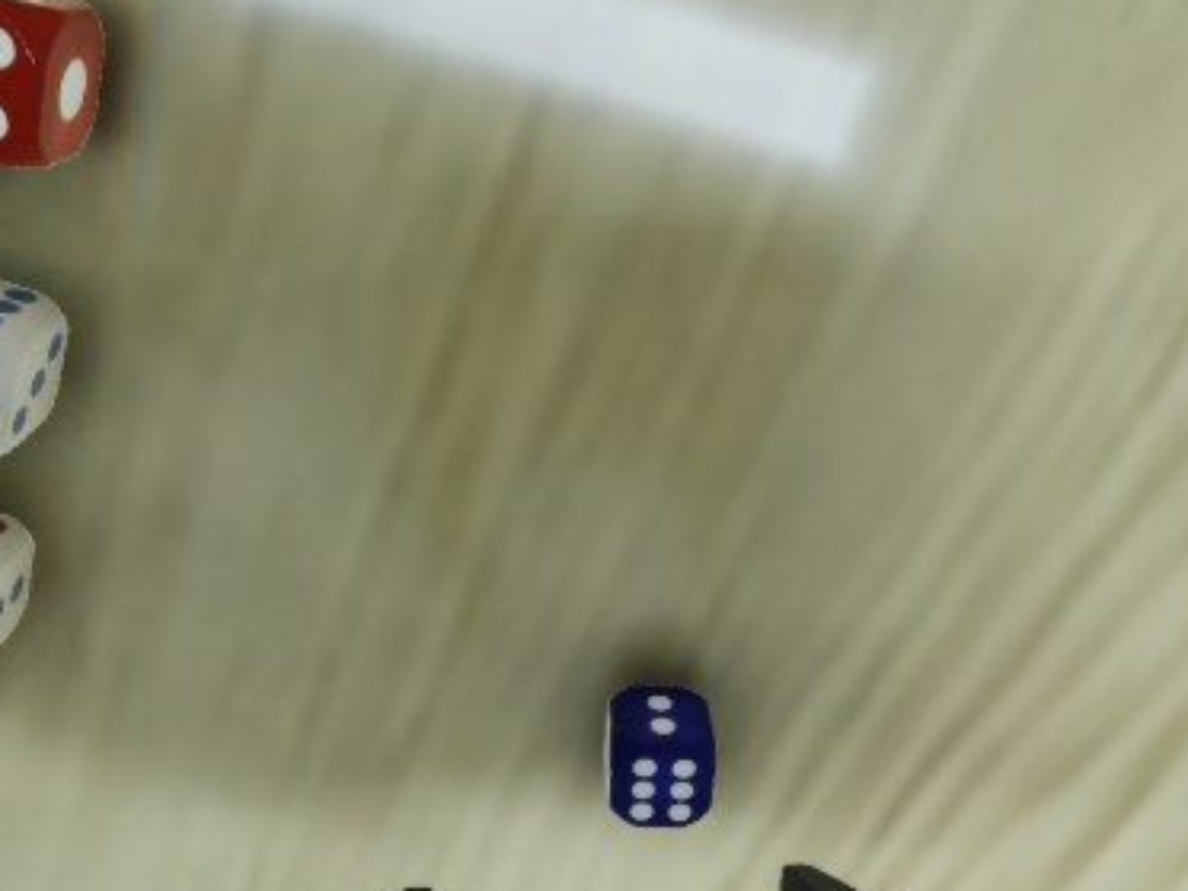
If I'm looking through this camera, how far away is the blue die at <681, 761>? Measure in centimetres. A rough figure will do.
12 cm
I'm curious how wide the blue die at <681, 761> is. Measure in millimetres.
13 mm
